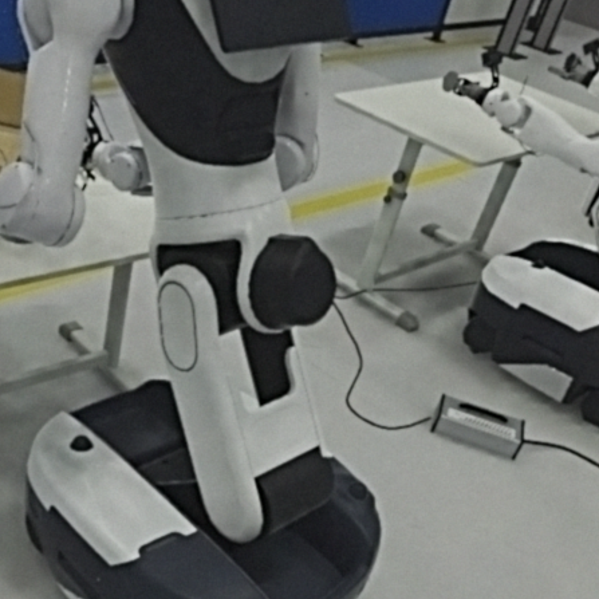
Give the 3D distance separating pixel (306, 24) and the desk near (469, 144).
Straight line: 5.3 feet.

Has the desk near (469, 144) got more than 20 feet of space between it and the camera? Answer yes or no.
No.

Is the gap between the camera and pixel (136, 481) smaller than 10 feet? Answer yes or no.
Yes.

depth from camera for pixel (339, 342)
That's 9.6 feet.

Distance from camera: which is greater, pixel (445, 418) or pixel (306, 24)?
Looks like pixel (445, 418).

